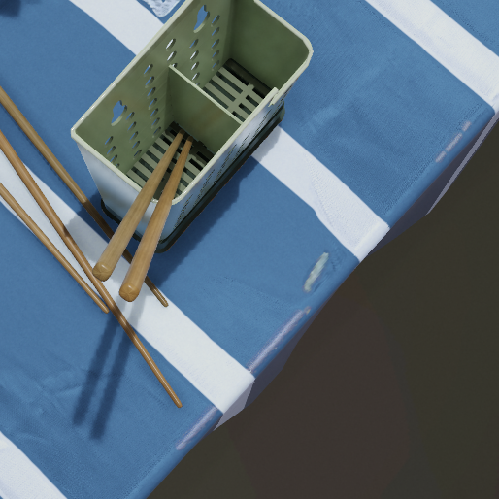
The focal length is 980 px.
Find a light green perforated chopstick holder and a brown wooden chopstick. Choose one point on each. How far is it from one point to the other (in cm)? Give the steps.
Light green perforated chopstick holder: pixel (258, 37), depth ≈ 58.7 cm
Brown wooden chopstick: pixel (83, 201), depth ≈ 63.8 cm
Difference in the image plane ≈ 14.3 cm
Depth difference = 63.8 − 58.7 = 5.1 cm
Total distance = √(difference in the image plane² + depth difference²) = √(14.3² + 5.1²) = 15.2 cm
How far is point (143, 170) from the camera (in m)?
0.625
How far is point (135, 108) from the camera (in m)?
0.556
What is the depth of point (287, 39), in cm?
56.3
